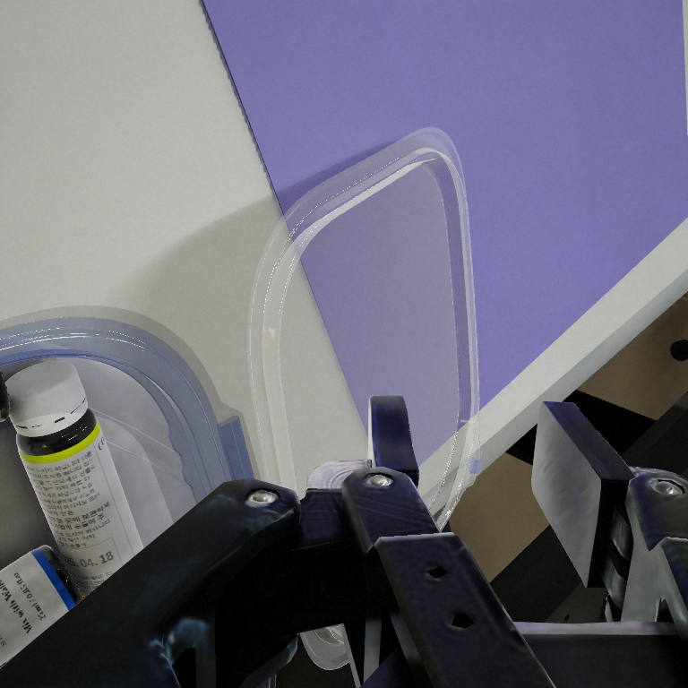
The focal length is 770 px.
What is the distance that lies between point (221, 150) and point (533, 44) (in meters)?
0.16

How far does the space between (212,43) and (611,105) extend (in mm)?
224

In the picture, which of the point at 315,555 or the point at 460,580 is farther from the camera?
the point at 315,555

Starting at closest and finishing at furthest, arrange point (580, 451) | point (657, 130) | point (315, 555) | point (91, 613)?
point (91, 613) < point (315, 555) < point (580, 451) < point (657, 130)

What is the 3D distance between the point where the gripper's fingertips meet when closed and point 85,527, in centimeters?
12.5

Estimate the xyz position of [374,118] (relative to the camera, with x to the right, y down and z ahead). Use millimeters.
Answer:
(11, -84, 288)

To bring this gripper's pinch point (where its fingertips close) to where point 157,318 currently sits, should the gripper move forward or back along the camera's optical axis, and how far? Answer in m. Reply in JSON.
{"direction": "forward", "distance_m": 0.086}

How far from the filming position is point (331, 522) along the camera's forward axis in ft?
0.39

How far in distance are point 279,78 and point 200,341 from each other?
0.09m

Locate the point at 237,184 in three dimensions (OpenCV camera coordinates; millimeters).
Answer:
(-36, -54, 260)

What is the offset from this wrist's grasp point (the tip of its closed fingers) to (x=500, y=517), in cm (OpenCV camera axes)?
(33.5, 38.1, 162.6)

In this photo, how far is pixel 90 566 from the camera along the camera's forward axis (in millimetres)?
237

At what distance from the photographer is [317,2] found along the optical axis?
25.8cm

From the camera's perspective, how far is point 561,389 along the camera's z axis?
0.44 metres

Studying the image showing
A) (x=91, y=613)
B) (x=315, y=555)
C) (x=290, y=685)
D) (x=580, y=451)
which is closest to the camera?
(x=91, y=613)

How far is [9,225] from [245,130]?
0.268 feet

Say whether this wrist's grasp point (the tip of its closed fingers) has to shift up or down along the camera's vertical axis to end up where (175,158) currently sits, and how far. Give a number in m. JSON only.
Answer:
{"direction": "up", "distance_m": 0.079}

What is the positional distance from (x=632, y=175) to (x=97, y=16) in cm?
29.5

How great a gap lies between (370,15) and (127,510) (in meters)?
0.19

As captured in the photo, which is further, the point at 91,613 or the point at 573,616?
the point at 573,616

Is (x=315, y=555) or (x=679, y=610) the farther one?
(x=315, y=555)

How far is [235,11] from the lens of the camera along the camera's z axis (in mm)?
240

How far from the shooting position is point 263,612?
11.6 cm

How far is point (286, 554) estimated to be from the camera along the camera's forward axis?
113 mm

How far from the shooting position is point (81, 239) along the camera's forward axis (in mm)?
231

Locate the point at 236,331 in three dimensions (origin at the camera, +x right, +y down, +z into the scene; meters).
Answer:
(-0.039, -0.005, 0.277)

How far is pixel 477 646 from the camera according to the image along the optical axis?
3.14 inches
